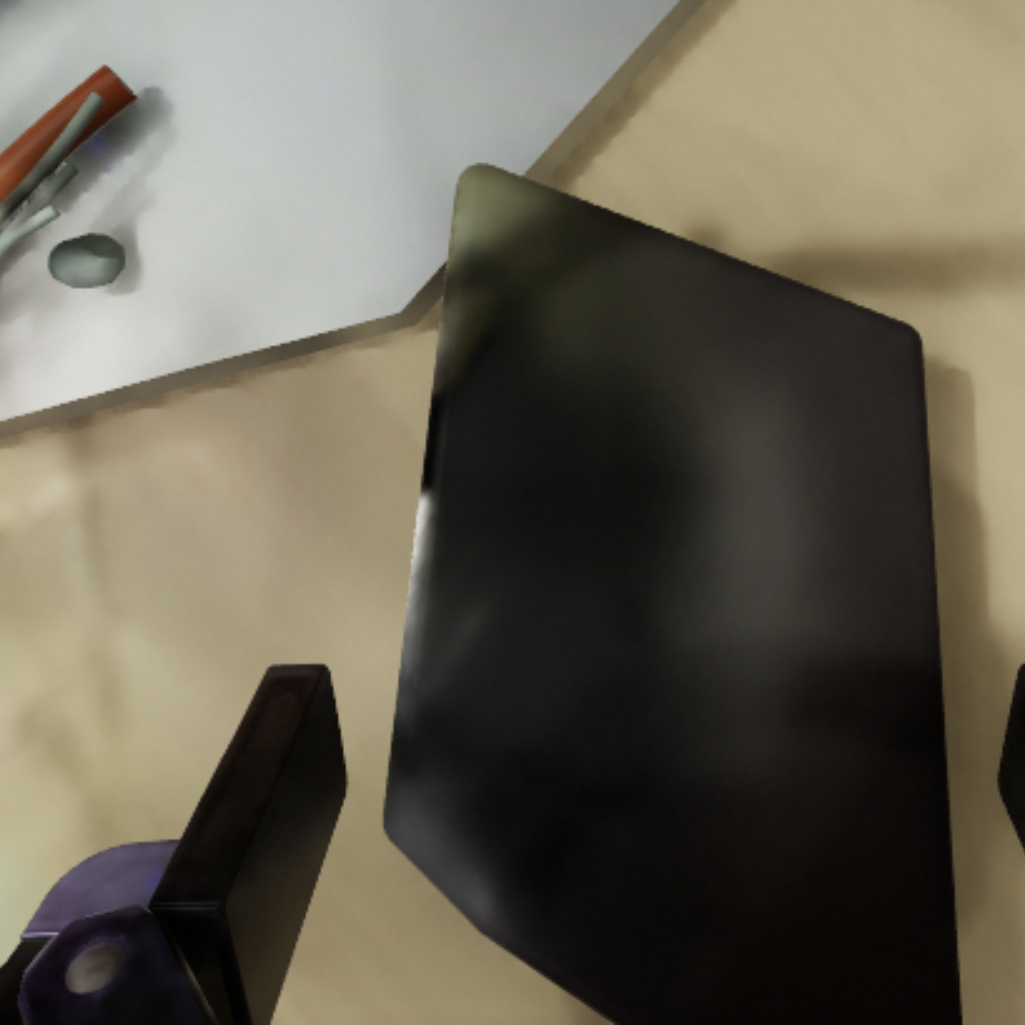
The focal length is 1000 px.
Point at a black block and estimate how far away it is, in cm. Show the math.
Position in the image: (615, 627)
Endpoints: (409, 593), (936, 593)
Apparent size = 936 - 409 = 527 px
Physical size ≈ 7.3 cm
Depth = focal length * physical size / apparent size = 1000 * 7.3 / 527 = 13.9 cm
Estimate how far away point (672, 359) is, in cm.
14.1
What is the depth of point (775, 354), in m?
0.14
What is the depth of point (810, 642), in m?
0.14
